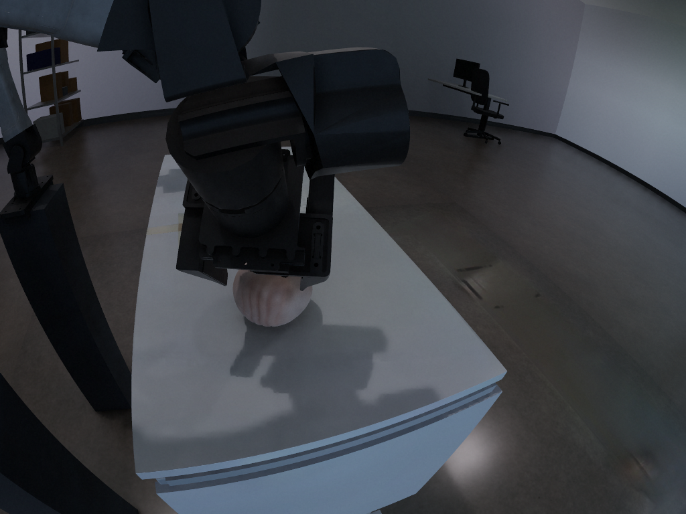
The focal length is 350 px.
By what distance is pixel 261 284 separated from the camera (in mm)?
335

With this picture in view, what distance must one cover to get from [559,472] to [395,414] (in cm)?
109.6

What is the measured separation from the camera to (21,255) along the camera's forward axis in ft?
1.814

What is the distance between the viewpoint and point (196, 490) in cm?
24.2

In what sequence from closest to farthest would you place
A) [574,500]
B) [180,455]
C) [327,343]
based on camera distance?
1. [180,455]
2. [327,343]
3. [574,500]

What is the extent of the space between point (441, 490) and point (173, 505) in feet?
2.938

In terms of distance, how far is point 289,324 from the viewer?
387 millimetres

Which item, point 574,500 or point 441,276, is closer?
point 574,500

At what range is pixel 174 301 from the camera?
39.0 centimetres

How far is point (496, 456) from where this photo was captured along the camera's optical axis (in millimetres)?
963

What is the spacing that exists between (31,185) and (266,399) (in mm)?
709

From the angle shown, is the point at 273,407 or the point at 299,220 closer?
the point at 299,220

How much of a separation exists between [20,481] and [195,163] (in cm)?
54.4

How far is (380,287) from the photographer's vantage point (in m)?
0.463

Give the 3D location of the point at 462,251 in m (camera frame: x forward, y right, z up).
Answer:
(2.045, 0.728, 0.035)

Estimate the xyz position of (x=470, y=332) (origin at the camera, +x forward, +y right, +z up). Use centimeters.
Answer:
(40.7, 15.8, -9.4)

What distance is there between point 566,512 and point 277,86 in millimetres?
1339

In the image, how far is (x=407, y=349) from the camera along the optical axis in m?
0.376

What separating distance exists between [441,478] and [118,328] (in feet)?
4.338

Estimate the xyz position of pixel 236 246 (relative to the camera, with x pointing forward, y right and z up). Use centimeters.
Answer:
(24.5, -7.7, 0.8)

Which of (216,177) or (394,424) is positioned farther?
(394,424)

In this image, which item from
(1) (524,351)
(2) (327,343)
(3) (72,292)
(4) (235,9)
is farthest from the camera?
(1) (524,351)

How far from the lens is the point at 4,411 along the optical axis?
29.3cm
